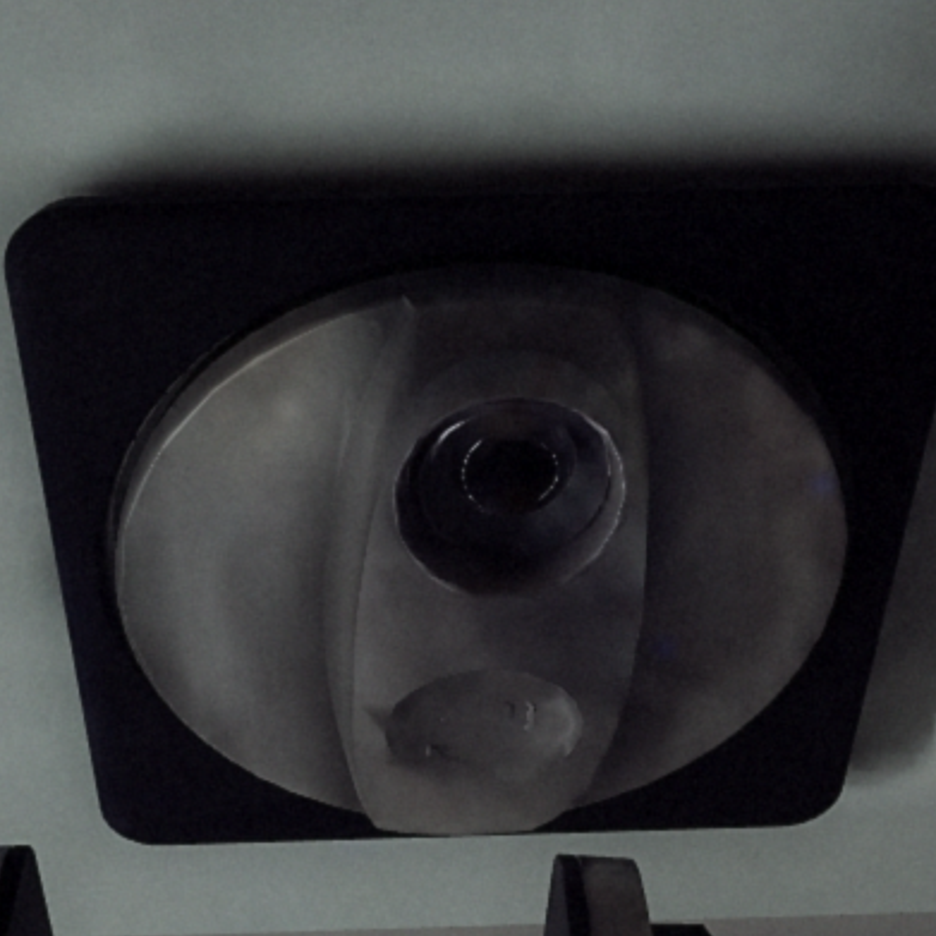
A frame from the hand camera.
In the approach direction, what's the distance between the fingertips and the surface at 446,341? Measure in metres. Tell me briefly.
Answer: About 0.028 meters along the axis.
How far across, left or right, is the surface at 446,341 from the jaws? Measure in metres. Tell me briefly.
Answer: Close to 0.013 meters to the right.
